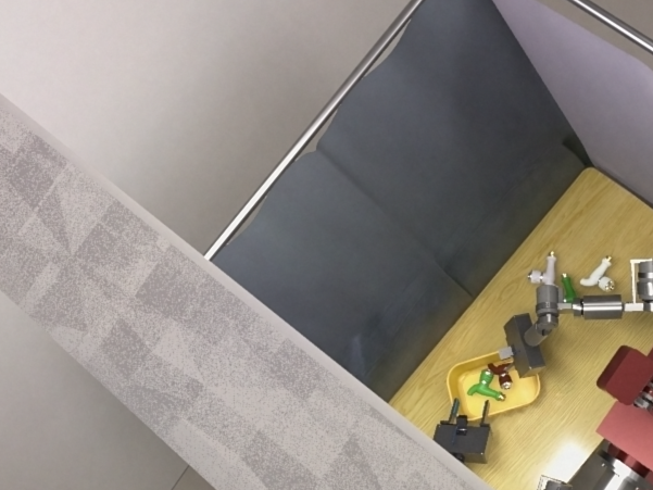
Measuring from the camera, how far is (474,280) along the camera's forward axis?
139.48 inches

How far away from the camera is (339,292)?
3.046 metres

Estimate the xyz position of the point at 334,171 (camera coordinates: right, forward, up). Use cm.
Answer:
(1.6, 269.8, 15.1)

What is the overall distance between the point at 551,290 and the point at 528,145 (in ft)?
1.237

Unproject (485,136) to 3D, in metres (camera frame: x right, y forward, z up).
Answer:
(0.373, 3.100, 0.256)

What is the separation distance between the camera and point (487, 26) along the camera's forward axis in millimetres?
2796

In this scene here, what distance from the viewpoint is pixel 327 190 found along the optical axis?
108.65 inches

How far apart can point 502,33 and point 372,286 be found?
2.255ft

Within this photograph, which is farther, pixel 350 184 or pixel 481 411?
pixel 481 411

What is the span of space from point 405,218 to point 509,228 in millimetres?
546

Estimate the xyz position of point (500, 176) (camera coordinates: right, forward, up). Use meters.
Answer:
(0.435, 3.295, 0.171)

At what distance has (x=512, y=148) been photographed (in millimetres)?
3239

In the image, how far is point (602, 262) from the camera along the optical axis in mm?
3485

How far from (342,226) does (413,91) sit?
0.351 m

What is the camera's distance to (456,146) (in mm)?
3020

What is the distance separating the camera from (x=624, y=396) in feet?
8.839

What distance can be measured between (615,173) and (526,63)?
2.101ft

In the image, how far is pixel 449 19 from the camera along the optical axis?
8.846 ft

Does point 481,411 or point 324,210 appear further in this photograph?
point 481,411

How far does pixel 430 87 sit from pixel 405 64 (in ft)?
0.461
